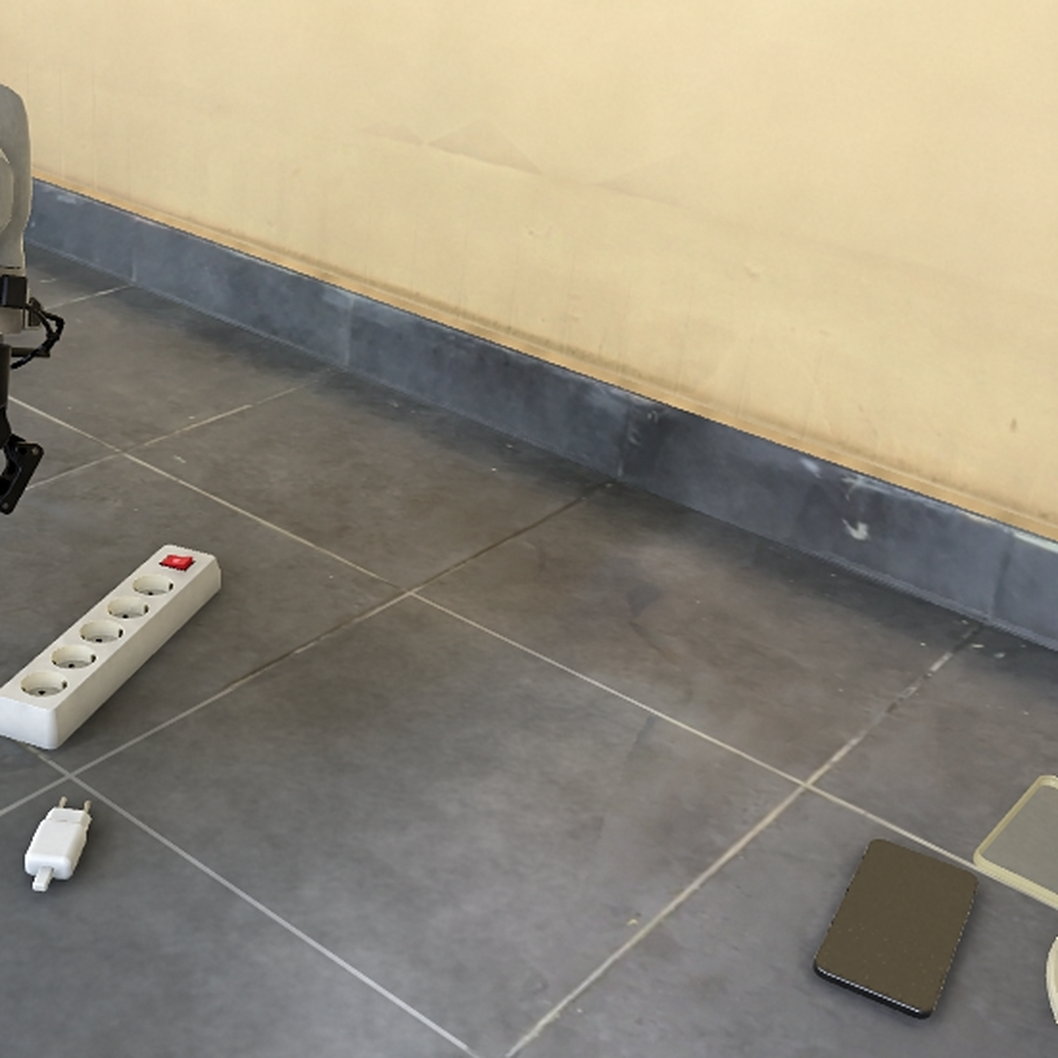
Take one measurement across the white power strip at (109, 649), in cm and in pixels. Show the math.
Physical span ≈ 6.4 cm
Edge pixels: (80, 619), (133, 673)
Apparent span = √((133 - 80)² + (673 - 619)²) = 76 px
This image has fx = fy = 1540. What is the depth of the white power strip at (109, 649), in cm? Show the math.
Distance = focal length · physical span / apparent span = 1540 · 6.4 / 76 = 129.7 cm
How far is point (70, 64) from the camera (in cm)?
208.4
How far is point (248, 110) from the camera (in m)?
1.88
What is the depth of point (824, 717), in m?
1.28
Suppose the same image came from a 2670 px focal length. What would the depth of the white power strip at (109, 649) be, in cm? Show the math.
Distance = focal length · physical span / apparent span = 2670 · 6.4 / 76 = 224.8 cm
